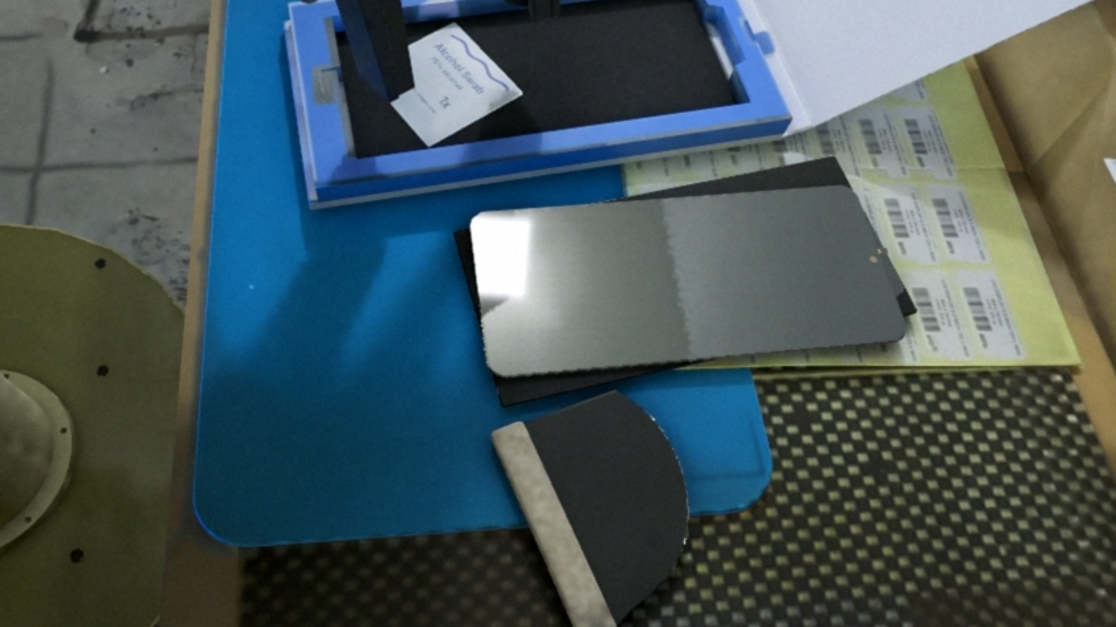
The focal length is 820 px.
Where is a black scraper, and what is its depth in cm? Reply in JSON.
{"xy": [616, 456], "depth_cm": 29.7}
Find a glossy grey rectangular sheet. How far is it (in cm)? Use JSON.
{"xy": [654, 248], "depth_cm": 33.3}
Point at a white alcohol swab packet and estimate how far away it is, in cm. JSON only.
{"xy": [443, 104], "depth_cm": 35.9}
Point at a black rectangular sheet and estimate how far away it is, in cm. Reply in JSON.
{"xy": [752, 180], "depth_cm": 35.2}
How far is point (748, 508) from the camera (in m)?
0.299
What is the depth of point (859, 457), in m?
0.309
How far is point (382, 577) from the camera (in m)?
0.283
